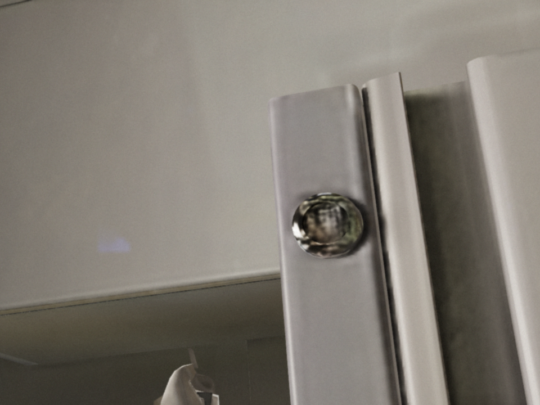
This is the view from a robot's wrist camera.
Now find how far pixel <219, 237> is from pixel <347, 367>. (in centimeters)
58.5 cm.
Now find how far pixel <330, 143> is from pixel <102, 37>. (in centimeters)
72.2 cm.
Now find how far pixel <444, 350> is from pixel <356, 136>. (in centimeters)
7.1 cm.
